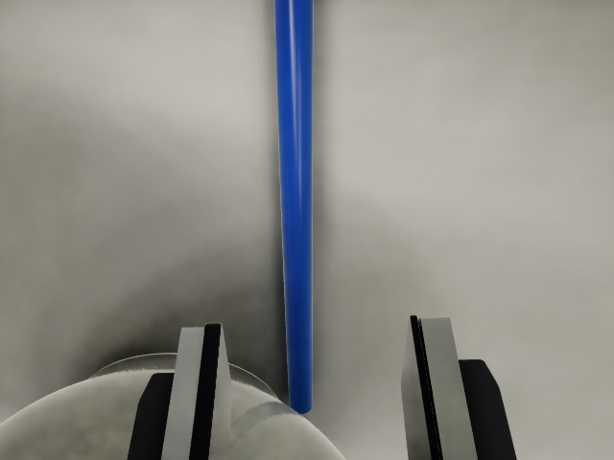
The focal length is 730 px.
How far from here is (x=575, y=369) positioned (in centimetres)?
24.4

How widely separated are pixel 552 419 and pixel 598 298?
0.07 metres

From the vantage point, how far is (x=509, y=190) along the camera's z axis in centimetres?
19.1

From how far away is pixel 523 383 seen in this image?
0.818 ft

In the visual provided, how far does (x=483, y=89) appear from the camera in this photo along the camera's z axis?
0.557ft

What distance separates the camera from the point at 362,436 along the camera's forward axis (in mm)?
272

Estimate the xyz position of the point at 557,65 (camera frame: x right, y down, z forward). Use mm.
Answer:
(57, -37, 165)

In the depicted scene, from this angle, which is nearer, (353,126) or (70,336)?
(353,126)

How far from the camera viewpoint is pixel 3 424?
0.658ft

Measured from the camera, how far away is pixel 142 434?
111 millimetres

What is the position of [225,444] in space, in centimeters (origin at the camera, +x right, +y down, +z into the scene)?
(-1.4, 3.6, 12.4)

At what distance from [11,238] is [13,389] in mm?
75

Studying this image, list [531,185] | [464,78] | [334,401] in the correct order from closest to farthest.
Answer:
[464,78]
[531,185]
[334,401]

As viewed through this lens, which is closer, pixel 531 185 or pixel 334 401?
pixel 531 185

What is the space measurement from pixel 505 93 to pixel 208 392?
10.2 centimetres

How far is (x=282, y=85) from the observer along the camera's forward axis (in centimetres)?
16.1
